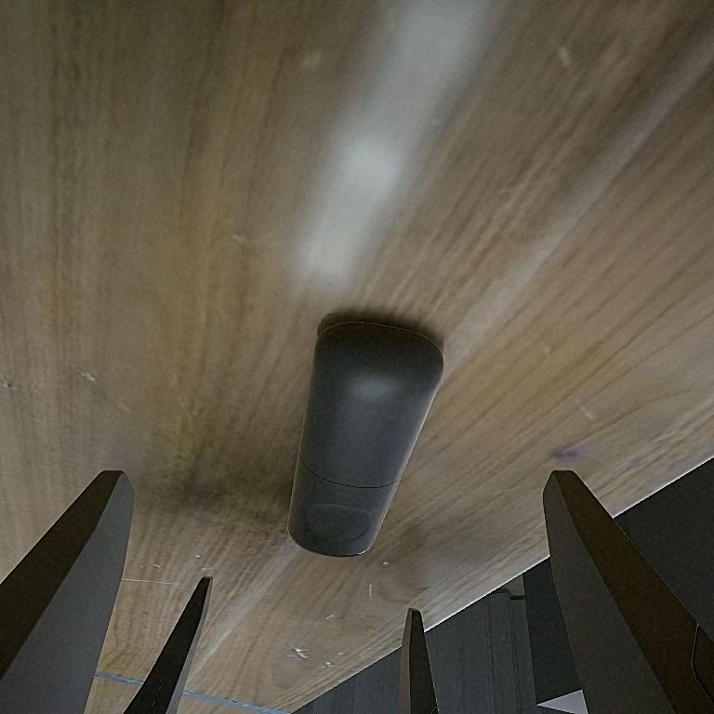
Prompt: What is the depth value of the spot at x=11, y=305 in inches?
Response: Roughly 7.5 in.

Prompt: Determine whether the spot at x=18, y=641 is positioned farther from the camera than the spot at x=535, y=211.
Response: Nope.

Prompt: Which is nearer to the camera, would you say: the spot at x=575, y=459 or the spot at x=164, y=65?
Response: The spot at x=164, y=65 is closer.

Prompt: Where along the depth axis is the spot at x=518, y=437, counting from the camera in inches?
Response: The depth is 8.5 in.

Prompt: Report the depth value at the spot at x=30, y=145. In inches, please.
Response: Estimated at 5.9 in.

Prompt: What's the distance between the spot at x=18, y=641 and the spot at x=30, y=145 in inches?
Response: Roughly 4.7 in.

